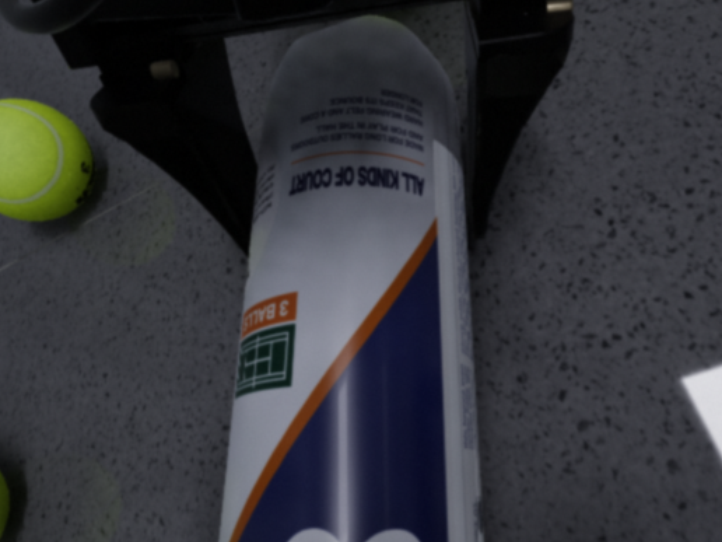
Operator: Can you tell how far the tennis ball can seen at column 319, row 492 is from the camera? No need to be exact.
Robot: 11 cm
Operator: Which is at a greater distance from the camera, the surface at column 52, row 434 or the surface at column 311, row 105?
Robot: The surface at column 52, row 434
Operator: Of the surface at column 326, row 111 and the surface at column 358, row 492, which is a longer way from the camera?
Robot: The surface at column 326, row 111
